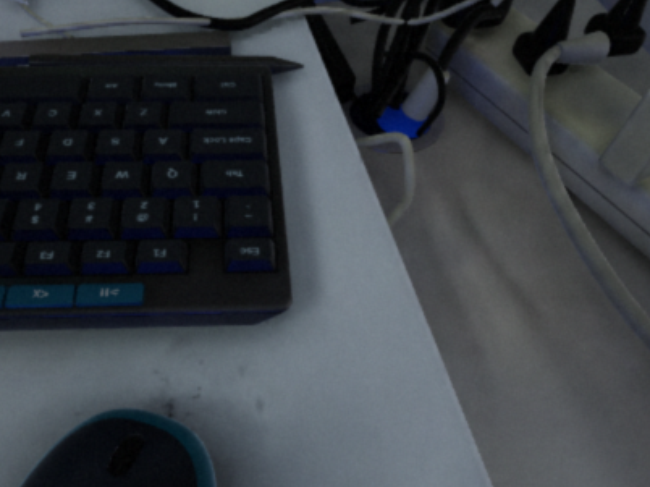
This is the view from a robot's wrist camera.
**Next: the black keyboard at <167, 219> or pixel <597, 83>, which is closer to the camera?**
The black keyboard at <167, 219> is closer to the camera.

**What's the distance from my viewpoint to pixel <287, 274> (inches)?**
Approximately 7.3in.

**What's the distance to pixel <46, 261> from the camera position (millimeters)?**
Somewhere near 170mm.

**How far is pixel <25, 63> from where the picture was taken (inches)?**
Maybe 10.5in.

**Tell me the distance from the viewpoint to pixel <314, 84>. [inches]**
11.1in.

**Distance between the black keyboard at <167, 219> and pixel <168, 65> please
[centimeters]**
My estimate is 11.2cm.

